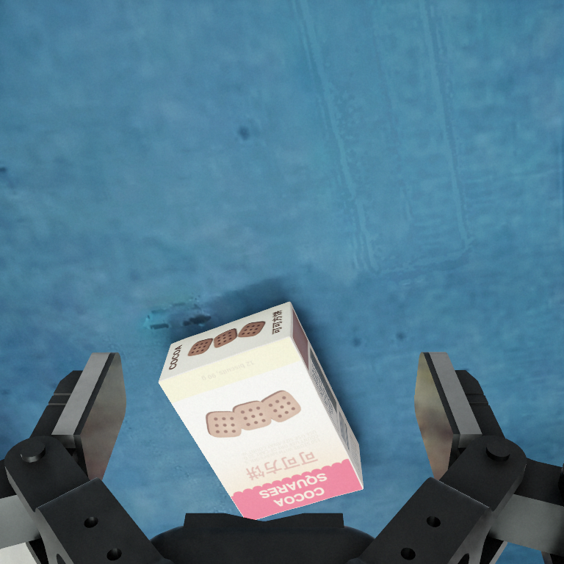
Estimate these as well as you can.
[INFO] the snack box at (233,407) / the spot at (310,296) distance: 10 cm.
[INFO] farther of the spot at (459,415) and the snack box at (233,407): The snack box at (233,407).
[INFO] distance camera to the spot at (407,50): 37 cm.
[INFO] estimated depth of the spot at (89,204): 42 cm.
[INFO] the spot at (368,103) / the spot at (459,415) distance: 28 cm.
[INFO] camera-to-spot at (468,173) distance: 40 cm.
